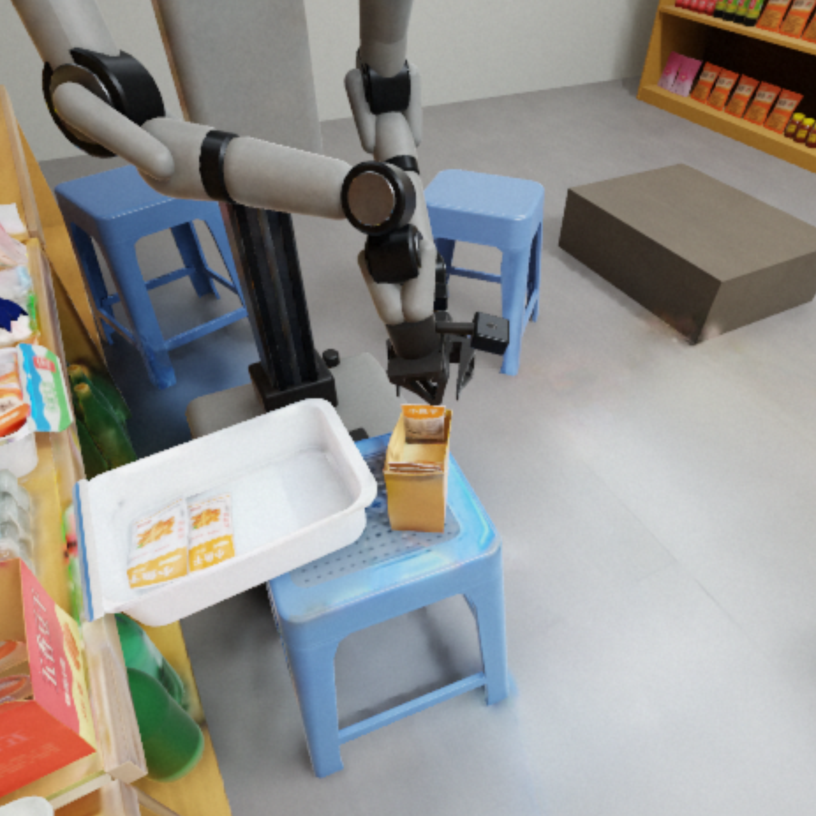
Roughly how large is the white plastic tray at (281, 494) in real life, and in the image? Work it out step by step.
Physical size ≈ 33.6 cm
Opposite edges: (79, 568), (366, 465)
Size in the image = √((366 − 79)² + (568 − 465)²) = 305 px
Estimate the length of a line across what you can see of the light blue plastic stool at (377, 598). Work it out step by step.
Physical size ≈ 29.5 cm
Opposite edges: (276, 625), (502, 567)
Size in the image = √((502 − 276)² + (625 − 567)²) = 233 px
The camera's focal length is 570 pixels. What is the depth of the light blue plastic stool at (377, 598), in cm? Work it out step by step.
Distance from the camera = focal length × physical size / size in the image = 570 × 29.5 / 233 = 72.2 cm
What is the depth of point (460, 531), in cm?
76.0
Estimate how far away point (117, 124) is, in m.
0.527
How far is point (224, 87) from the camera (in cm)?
70.6
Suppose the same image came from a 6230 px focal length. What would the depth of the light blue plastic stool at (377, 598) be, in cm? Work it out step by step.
Distance from the camera = focal length × physical size / size in the image = 6230 × 29.5 / 233 = 788.8 cm
